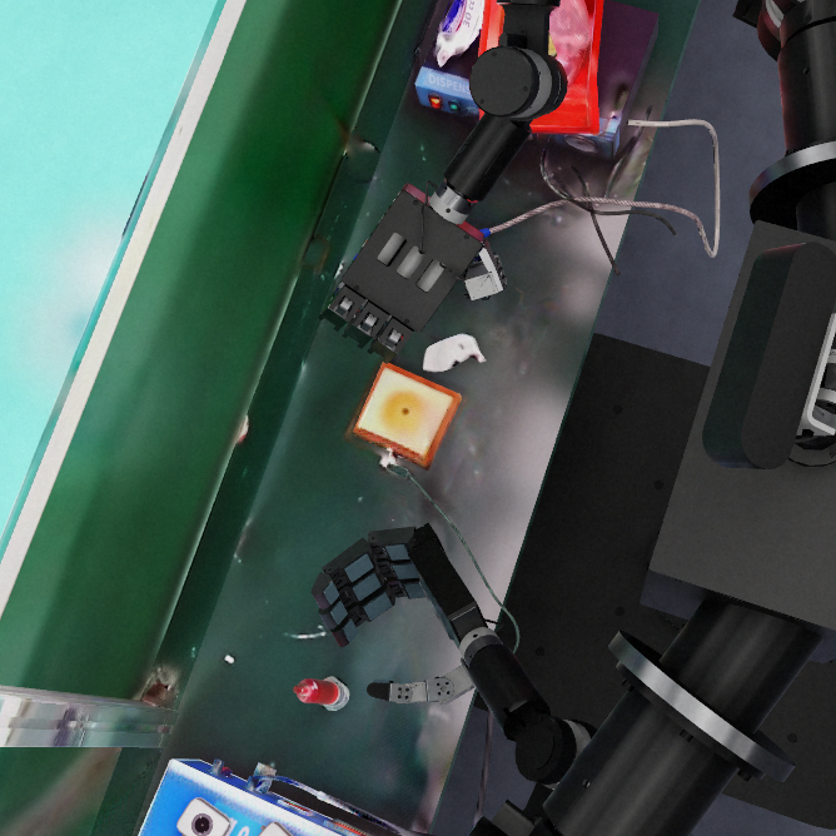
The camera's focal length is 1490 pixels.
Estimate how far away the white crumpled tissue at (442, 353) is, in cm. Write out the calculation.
True span ≈ 6.8 cm
Edges: (423, 358), (478, 346)
Span in pixels = sqrt((478 - 423)^2 + (358 - 346)^2) = 56 px
Depth = focal length * true span / span in pixels = 1490 * 6.8 / 56 = 180.9 cm
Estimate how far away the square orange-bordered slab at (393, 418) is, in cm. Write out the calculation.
True span ≈ 10.4 cm
Edges: (364, 405), (442, 440)
Span in pixels = sqrt((442 - 364)^2 + (440 - 405)^2) = 85 px
Depth = focal length * true span / span in pixels = 1490 * 10.4 / 85 = 182.3 cm
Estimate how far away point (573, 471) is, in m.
2.134
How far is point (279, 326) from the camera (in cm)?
184.0
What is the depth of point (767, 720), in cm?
201.9
